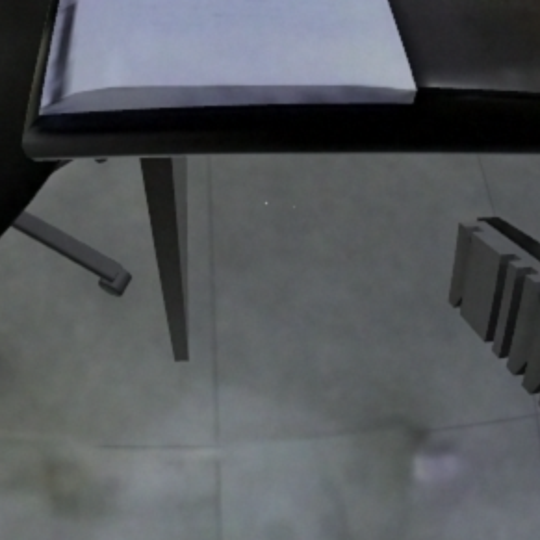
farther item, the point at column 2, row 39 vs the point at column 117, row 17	point at column 2, row 39
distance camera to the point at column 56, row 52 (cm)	33.1
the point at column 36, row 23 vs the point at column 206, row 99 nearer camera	point at column 206, row 99
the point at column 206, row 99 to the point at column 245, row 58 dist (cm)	3.3
